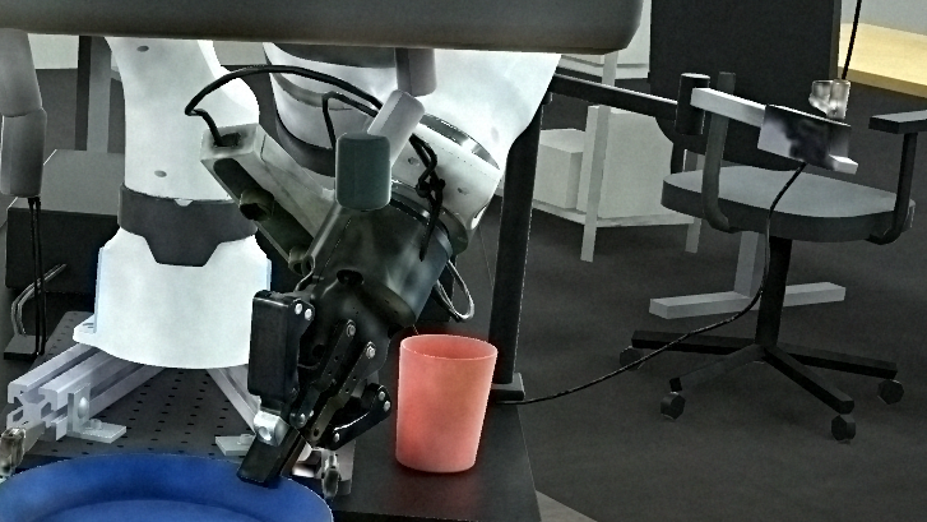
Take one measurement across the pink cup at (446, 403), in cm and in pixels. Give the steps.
Real size ≈ 7.4 cm
Edge pixels: (397, 400), (485, 407)
Size in the image = √((485 − 397)² + (407 − 400)²) = 88 px
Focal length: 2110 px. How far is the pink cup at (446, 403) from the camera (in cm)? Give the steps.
Distance from the camera = focal length × real size ÷ size in the image = 2110 × 7.4 ÷ 88 = 177.4 cm
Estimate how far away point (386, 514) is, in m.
1.677
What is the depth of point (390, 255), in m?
1.192
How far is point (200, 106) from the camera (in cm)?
171.0
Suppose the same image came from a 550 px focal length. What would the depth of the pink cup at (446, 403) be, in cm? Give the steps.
Distance from the camera = focal length × real size ÷ size in the image = 550 × 7.4 ÷ 88 = 46.2 cm
